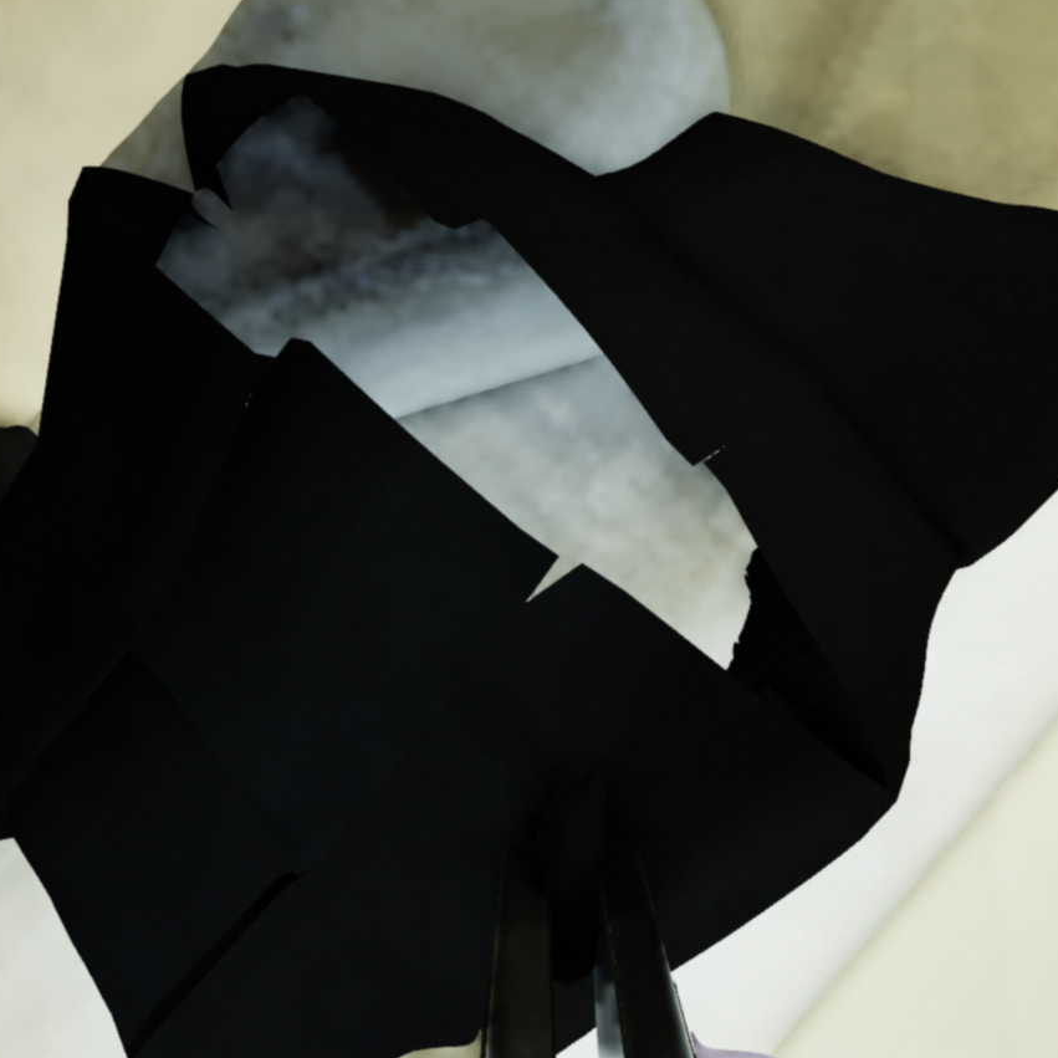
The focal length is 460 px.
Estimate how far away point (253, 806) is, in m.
0.096
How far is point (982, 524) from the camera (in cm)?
11.0
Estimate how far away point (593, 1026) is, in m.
0.095
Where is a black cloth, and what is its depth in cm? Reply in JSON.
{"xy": [311, 597], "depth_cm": 8.6}
